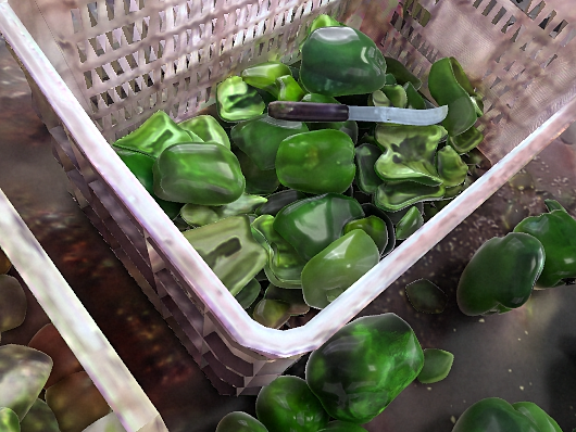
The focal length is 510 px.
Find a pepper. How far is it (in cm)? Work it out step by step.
Pixel: (501, 269)
Edge pixels: (481, 315), (520, 232)
Apparent size = sqrt((520 - 481)^2 + (315 - 232)^2) = 92 px
Actual size: about 11.1 cm
Distance = focal length * actual size / apparent size = 510 * 11.1 / 92 = 61.5 cm
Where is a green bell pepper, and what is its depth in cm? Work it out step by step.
Pixel: (385, 343)
Edge pixels: (321, 402), (411, 328)
Apparent size = sqrt((411 - 321)^2 + (402 - 328)^2) = 117 px
Actual size: about 11.6 cm
Distance = focal length * actual size / apparent size = 510 * 11.6 / 117 = 50.6 cm
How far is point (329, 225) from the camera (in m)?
0.594
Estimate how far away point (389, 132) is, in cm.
64.1
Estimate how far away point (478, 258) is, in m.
0.604
